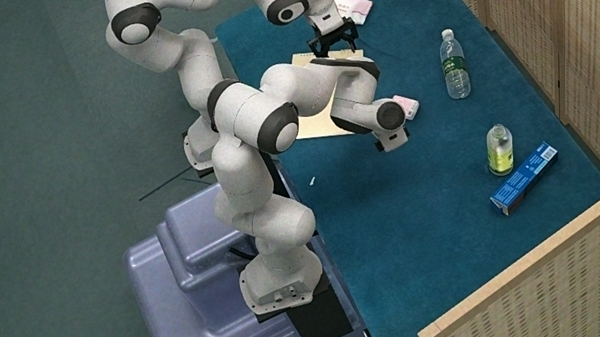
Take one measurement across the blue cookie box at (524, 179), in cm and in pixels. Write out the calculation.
Actual span: about 22.4 cm
Edges: (495, 210), (554, 148)
Span in the image = sqrt((554 - 495)^2 + (210 - 148)^2) = 86 px
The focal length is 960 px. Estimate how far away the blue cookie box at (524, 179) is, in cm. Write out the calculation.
Distance from the camera = focal length * actual span / span in the image = 960 * 22.4 / 86 = 250.0 cm
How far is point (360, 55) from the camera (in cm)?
287.7
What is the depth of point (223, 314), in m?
2.861
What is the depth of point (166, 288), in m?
3.043
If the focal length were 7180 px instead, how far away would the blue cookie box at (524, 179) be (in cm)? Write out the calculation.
Distance from the camera = focal length * actual span / span in the image = 7180 * 22.4 / 86 = 1870.1 cm
